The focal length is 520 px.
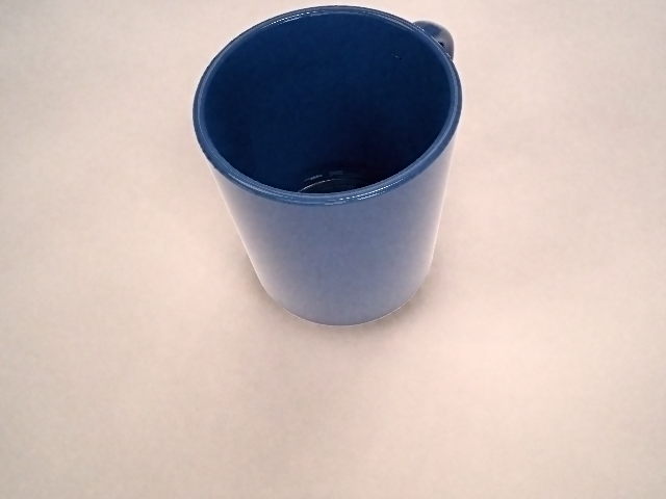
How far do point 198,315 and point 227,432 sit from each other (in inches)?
2.05

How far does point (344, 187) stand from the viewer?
9.67 inches

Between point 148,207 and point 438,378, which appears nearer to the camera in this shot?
point 438,378

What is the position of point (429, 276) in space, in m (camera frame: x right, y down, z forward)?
(0.042, 0.012, 0.228)

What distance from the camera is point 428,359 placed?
0.210 m

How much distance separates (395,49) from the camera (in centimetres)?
17.6

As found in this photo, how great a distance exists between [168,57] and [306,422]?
227 millimetres

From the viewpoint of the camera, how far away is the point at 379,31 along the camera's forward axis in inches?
6.84

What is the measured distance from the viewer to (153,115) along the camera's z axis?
0.941 feet

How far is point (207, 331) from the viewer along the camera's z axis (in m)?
0.223

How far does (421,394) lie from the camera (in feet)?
0.667

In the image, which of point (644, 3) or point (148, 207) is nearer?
point (148, 207)

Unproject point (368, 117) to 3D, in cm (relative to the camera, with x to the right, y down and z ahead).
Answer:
(1.5, -5.3, 21.2)

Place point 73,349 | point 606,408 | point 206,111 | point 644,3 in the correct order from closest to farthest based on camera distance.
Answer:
point 206,111
point 606,408
point 73,349
point 644,3

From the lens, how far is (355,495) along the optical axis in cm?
18.8

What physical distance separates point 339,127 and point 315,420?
0.391ft

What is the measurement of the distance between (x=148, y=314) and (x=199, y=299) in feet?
0.075
